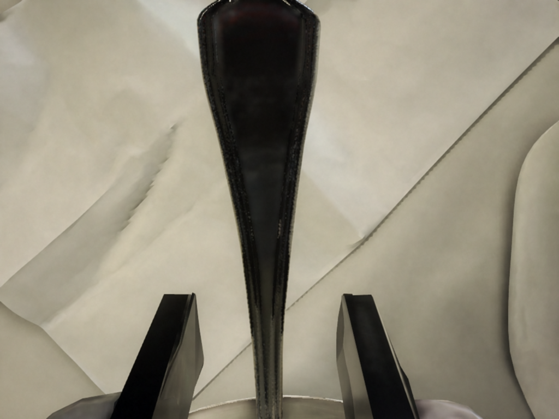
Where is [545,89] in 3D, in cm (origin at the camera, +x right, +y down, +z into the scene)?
(10.8, -4.9, 16.9)

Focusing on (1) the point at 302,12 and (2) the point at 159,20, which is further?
(2) the point at 159,20

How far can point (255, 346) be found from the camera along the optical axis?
3.68 inches

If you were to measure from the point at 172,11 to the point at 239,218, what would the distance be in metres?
0.11

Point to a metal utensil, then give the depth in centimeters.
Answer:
(242, 44), 6.6 centimeters

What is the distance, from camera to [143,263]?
15.5 cm

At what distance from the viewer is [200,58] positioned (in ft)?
0.22

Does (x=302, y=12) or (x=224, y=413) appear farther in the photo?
(x=224, y=413)

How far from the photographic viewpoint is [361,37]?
6.30 inches

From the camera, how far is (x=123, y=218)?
0.510 feet

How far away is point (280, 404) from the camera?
10.1 centimetres

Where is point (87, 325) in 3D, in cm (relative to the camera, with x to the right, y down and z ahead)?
(-7.2, 4.4, 15.5)

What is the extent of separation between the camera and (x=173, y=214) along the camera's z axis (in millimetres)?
154

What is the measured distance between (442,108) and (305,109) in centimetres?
11.2

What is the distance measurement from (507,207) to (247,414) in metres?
0.13

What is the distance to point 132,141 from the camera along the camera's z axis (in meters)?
0.15

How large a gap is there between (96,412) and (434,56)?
15.9 centimetres

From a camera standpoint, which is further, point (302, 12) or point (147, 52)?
point (147, 52)
